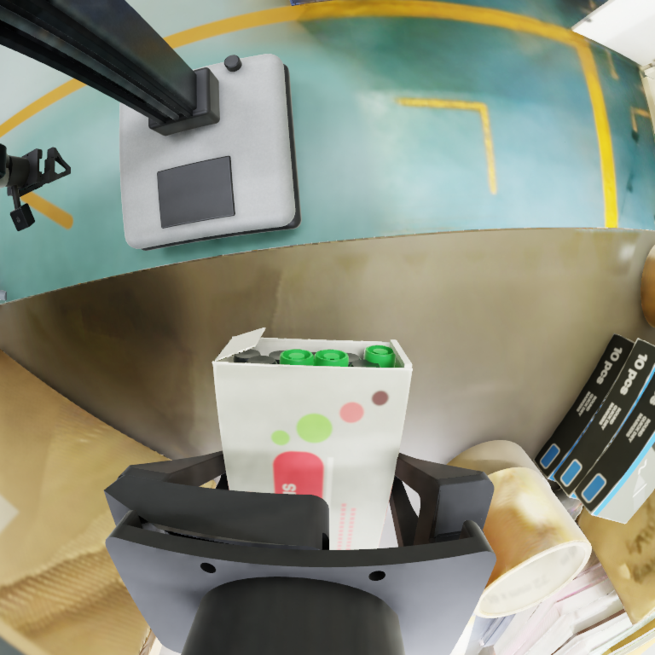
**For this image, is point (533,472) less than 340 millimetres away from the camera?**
Yes

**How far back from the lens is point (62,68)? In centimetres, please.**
It's 26.2 centimetres away.

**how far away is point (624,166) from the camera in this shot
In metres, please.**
0.823 metres from the camera.

